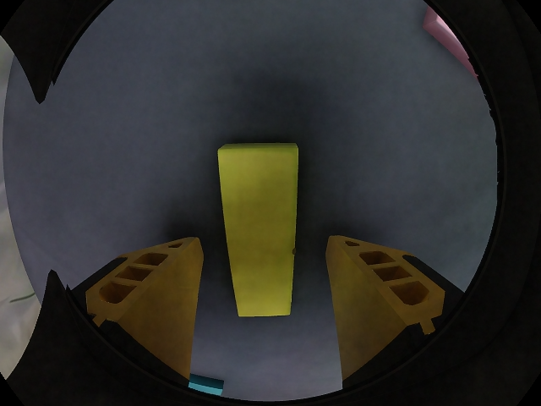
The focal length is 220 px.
distance from the point at (395,15) to the yellow long block at (256,204)	11 centimetres
closer one (the point at (300,27), the point at (351,224))	the point at (300,27)
d(the point at (351,224), the point at (300,27))	9 centimetres
the yellow long block at (256,204) depth (from camera)	9 centimetres
camera depth of the point at (278,13)	7 centimetres
camera-to-point at (482,211) distance	10 centimetres
depth to the point at (395,15)	6 centimetres
